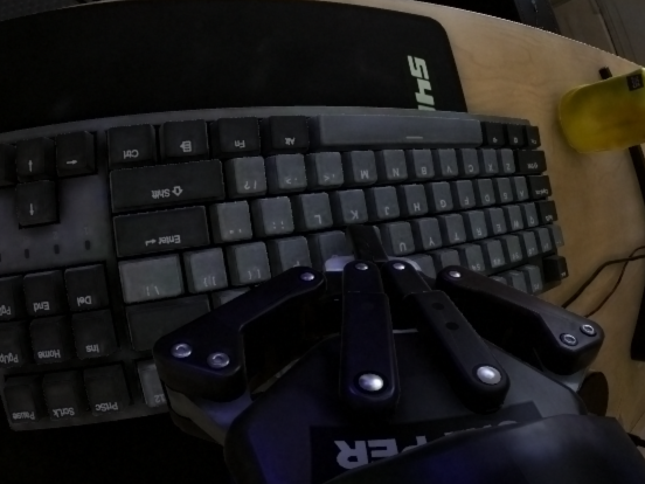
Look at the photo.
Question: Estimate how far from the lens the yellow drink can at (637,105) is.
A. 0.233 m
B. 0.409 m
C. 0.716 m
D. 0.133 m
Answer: A

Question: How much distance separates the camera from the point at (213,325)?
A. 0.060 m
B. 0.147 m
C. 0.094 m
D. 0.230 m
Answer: C

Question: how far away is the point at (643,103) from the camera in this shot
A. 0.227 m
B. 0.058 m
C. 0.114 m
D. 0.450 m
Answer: A

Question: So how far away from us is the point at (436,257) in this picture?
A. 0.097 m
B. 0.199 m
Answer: B

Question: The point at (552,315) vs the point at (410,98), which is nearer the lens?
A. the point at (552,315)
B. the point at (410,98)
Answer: A

